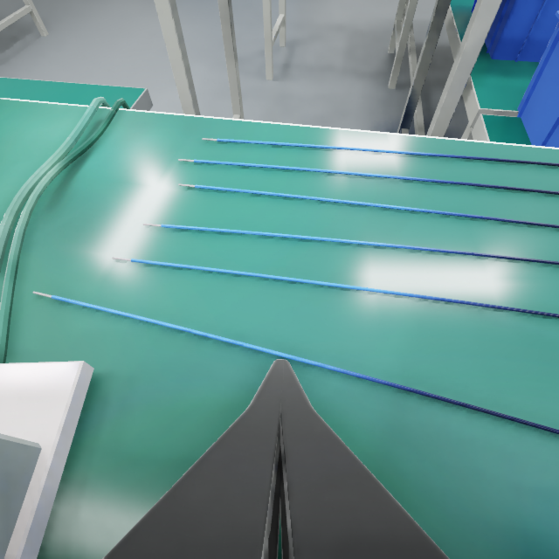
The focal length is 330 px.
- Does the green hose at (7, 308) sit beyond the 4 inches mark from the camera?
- yes
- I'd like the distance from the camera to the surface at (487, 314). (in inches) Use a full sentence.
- Looking through the camera, the surface at (487, 314) is about 5.6 inches away.
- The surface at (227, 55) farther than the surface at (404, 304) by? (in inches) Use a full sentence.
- The camera's distance to the surface at (227, 55) is greater than its distance to the surface at (404, 304) by 42.9 inches.
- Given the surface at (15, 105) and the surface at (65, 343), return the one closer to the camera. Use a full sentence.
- Of the surface at (15, 105) and the surface at (65, 343), the shallower in depth is the surface at (65, 343).
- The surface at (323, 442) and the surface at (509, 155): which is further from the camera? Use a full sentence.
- Of the surface at (323, 442) and the surface at (509, 155), the camera is farther from the surface at (509, 155).
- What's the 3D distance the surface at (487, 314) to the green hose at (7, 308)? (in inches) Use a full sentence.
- As the crow flies, the surface at (487, 314) to the green hose at (7, 308) is 8.1 inches.
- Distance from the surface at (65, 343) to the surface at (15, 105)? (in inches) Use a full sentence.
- A straight line from the surface at (15, 105) to the surface at (65, 343) would be 8.4 inches long.
